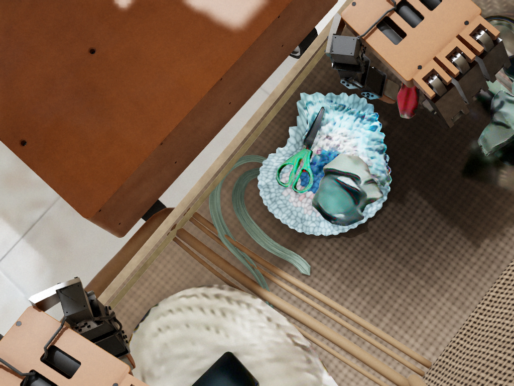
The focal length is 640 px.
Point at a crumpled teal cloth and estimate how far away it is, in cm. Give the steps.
Location: (349, 187)
Endpoints: (322, 216), (367, 165)
Size in pixels = sqrt((367 - 322)^2 + (216 - 165)^2) = 68 px
True size ≈ 10.0 cm
Distance = focal length * true size / size in pixels = 640 * 10.0 / 68 = 94.1 cm
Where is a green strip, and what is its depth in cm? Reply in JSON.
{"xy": [214, 199], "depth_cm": 94.2}
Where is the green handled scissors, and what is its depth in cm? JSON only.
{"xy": [316, 123], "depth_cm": 94.6}
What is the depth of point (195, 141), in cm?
104.5
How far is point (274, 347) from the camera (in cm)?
86.8
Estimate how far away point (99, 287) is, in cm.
95.6
